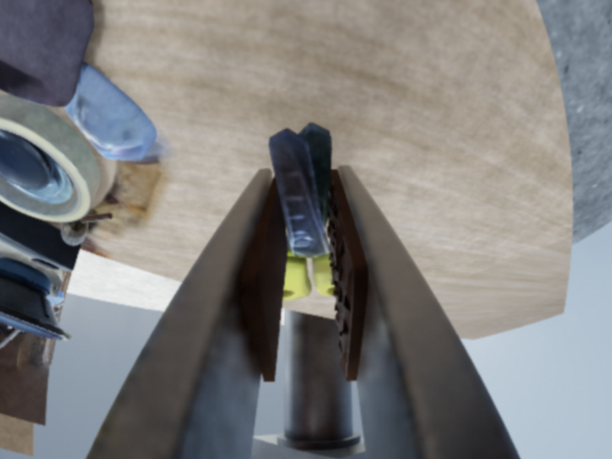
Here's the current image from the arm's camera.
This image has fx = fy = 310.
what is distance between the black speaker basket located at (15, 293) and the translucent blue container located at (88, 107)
14.4 inches

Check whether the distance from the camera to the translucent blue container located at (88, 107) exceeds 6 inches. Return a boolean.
False

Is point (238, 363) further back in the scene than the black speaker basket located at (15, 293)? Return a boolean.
False

